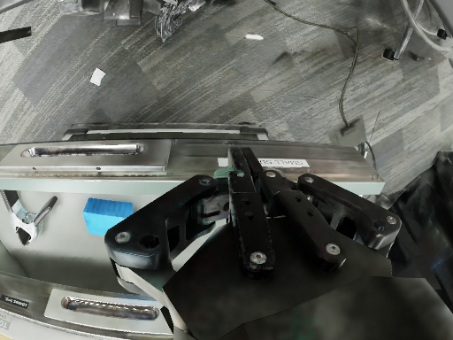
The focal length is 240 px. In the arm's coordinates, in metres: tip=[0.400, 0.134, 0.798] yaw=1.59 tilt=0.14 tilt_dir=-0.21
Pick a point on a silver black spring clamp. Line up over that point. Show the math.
Silver black spring clamp: pixel (34, 232)
Going straight down, the gripper lands at: (208, 47)
Gap right in the picture ≈ -0.289 m
Gap up in the picture ≈ -0.173 m
Picture right, in the arm's axes = (cos(yaw), sin(yaw)) = (cos(1.59), sin(1.59)) = (-0.019, 1.000)
Picture up, in the arm's axes = (-sin(yaw), cos(yaw)) = (-1.000, -0.019)
Move = gap right * picture right + gap up * picture up = -0.289 * (-0.019, 1.000) + (-0.173) * (-1.000, -0.019) = (0.178, -0.286) m
Goal = tip + move = (0.400, 0.134) + (0.178, -0.286) = (0.578, -0.152) m
Length of the move = sqrt(0.178^2 + (-0.286)^2) = 0.337 m
Lined up already (within 0.02 m)? 0.337 >= 0.02, so no
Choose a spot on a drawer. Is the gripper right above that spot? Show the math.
Drawer: pixel (16, 297)
Going straight down, the gripper lands at: (208, 47)
Gap right in the picture ≈ -0.326 m
Gap up in the picture ≈ -0.238 m
Picture right, in the arm's axes = (cos(yaw), sin(yaw)) = (cos(1.59), sin(1.59)) = (-0.019, 1.000)
Picture up, in the arm's axes = (-sin(yaw), cos(yaw)) = (-1.000, -0.019)
Move = gap right * picture right + gap up * picture up = -0.326 * (-0.019, 1.000) + (-0.238) * (-1.000, -0.019) = (0.244, -0.321) m
Goal = tip + move = (0.400, 0.134) + (0.244, -0.321) = (0.644, -0.187) m
Length of the move = sqrt(0.244^2 + (-0.321)^2) = 0.403 m
Lined up (within 0.02 m)? 0.403 >= 0.02, so no
